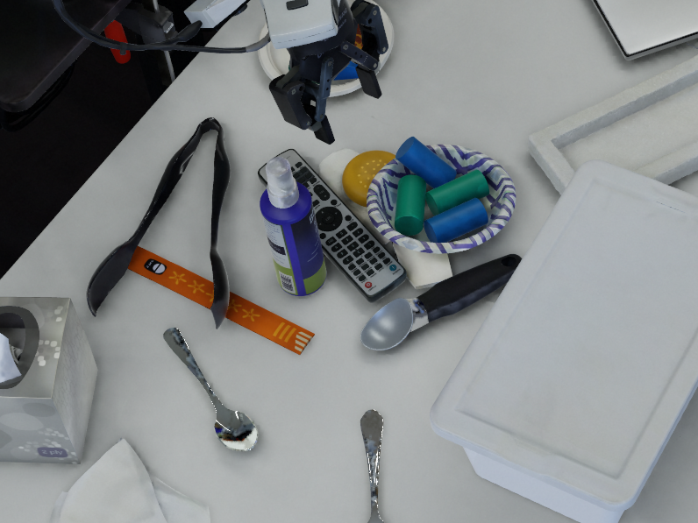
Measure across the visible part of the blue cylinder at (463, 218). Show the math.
Actual span ≈ 6.4 cm
Edges: (427, 235), (484, 209)
Span in pixels = √((484 − 427)² + (235 − 209)²) = 63 px
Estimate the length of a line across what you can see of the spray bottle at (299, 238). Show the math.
Actual span ≈ 5.0 cm
Edges: (269, 246), (319, 234)
Span in pixels = √((319 − 269)² + (246 − 234)²) = 51 px
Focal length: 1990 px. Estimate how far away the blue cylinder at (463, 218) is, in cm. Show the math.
Depth = focal length × actual span / span in pixels = 1990 × 6.4 / 63 = 202.2 cm
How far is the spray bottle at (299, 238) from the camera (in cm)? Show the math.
Depth = focal length × actual span / span in pixels = 1990 × 5.0 / 51 = 195.1 cm
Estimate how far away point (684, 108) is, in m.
2.08
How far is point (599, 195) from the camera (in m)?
1.90
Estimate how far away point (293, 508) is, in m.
1.89
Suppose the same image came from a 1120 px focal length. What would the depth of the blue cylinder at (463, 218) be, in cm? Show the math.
Depth = focal length × actual span / span in pixels = 1120 × 6.4 / 63 = 113.8 cm
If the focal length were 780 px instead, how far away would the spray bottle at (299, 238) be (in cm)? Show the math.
Depth = focal length × actual span / span in pixels = 780 × 5.0 / 51 = 76.5 cm
